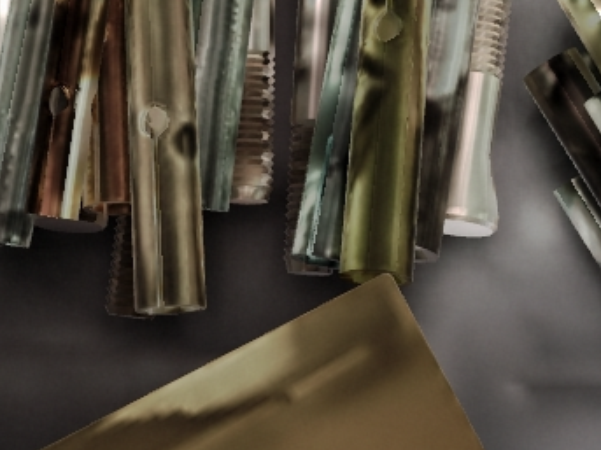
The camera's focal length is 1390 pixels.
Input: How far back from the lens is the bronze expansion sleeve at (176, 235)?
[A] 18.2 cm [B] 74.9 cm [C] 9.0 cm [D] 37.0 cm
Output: A
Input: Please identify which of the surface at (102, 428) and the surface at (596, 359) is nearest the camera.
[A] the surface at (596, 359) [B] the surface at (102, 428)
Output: B
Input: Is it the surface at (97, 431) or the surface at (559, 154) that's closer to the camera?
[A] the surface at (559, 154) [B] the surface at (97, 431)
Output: B
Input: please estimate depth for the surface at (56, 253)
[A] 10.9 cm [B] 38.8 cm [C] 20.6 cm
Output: C
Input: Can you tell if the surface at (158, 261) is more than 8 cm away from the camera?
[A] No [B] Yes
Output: B
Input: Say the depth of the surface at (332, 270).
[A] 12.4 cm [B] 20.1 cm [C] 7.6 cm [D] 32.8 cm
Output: B
